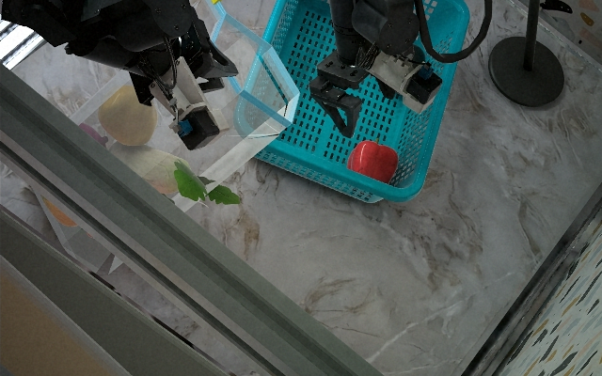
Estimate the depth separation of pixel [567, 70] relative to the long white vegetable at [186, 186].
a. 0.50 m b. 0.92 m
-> a
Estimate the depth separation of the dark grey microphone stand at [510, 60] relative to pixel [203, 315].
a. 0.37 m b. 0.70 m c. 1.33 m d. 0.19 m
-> c
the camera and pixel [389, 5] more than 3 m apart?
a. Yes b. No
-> b
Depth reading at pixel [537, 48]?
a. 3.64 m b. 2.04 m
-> b
